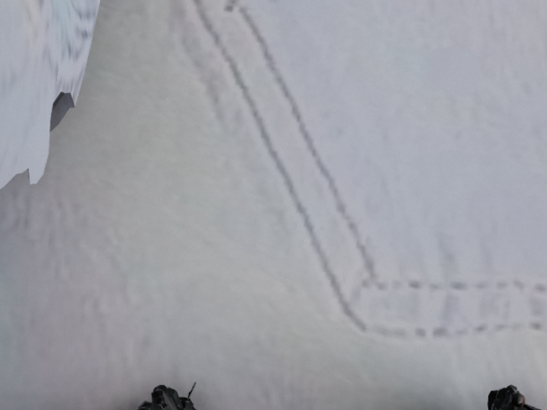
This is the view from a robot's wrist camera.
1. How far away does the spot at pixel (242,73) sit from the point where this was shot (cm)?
11.4cm
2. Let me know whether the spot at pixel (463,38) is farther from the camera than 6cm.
Yes
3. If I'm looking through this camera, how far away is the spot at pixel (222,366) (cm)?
9.9cm
